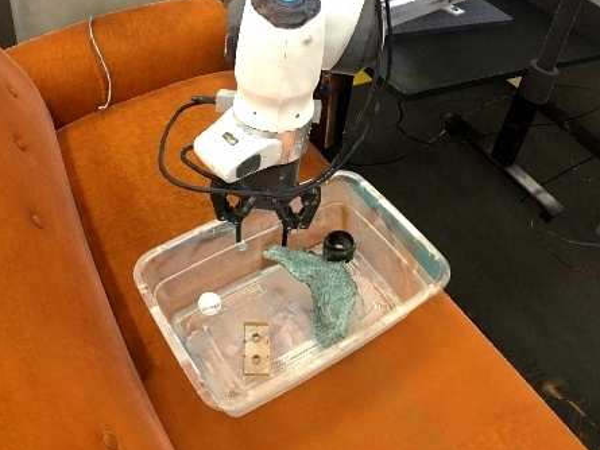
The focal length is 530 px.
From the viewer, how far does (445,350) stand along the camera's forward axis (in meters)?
0.81

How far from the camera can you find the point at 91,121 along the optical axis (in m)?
1.16

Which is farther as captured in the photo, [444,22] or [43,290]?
[444,22]

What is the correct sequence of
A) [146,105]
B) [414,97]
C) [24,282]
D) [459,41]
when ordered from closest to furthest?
[24,282] < [414,97] < [459,41] < [146,105]

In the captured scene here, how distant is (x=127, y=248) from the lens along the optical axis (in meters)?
0.93

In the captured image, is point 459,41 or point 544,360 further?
point 544,360

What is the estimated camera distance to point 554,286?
147.9 cm

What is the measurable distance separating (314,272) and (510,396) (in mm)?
373

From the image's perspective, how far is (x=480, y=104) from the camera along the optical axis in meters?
2.15

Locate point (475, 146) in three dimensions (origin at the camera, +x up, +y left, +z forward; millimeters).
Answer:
(290, -638, 1835)

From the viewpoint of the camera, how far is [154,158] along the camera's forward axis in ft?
3.55

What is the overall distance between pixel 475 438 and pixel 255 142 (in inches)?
20.70

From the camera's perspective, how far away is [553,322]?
1.38m

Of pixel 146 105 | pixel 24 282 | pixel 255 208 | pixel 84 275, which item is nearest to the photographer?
pixel 24 282

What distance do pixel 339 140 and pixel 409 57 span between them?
0.37m

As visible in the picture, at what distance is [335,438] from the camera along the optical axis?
70.3 centimetres

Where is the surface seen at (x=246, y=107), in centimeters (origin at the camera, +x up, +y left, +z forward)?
(11.9, 5.7, 52.7)

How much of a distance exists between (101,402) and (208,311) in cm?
29.0

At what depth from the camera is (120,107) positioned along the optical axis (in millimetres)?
1202

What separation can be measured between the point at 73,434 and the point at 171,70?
1.02 m

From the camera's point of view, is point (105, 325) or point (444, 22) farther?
point (444, 22)

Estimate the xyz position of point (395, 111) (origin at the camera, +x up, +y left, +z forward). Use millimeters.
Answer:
(455, -377, 2040)

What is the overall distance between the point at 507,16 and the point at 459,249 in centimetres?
75.7
